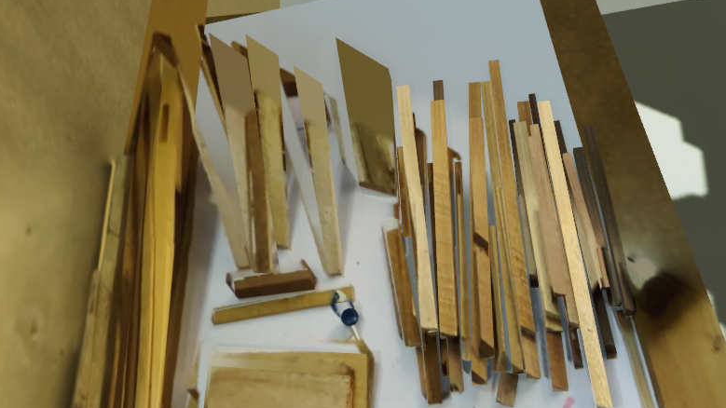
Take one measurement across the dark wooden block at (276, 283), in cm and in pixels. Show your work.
True span: about 11.6 cm
Opposite edges: (235, 288), (312, 279)
Span in pixels = sqrt((312 - 235)^2 + (288 - 279)^2) = 78 px
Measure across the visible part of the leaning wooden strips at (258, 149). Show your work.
True span: about 8.1 cm
Opposite edges: (231, 154), (284, 145)
Span in pixels = sqrt((284 - 231)^2 + (154 - 145)^2) = 54 px
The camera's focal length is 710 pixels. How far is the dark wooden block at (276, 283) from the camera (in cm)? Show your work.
Depth = focal length * true span / span in pixels = 710 * 11.6 / 78 = 105.6 cm
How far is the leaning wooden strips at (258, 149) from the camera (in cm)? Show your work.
Depth = focal length * true span / span in pixels = 710 * 8.1 / 54 = 106.5 cm
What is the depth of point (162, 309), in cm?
103.2
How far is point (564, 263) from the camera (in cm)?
97.4
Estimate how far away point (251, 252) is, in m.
1.06
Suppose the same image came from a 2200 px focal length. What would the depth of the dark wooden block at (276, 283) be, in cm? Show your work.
Depth = focal length * true span / span in pixels = 2200 * 11.6 / 78 = 327.2 cm
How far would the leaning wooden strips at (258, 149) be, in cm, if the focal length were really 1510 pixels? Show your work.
Depth = focal length * true span / span in pixels = 1510 * 8.1 / 54 = 226.5 cm
